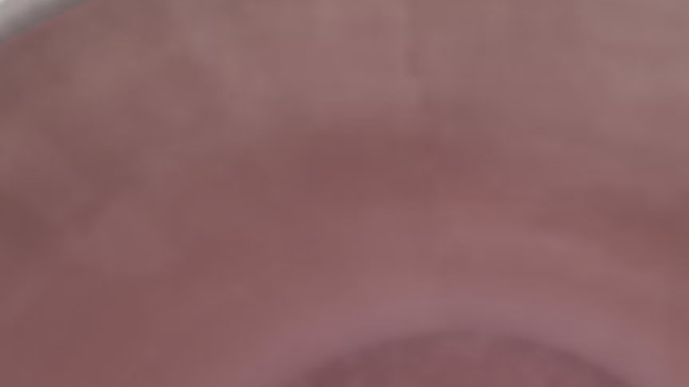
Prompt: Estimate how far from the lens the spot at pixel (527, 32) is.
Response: I'd say 0.081m.

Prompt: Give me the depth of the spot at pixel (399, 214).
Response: The camera is 0.111m from the spot at pixel (399, 214).

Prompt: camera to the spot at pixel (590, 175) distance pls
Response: About 0.098m.

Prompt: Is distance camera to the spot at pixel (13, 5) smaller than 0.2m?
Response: Yes

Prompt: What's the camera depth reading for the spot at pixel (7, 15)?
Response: Maybe 0.072m.

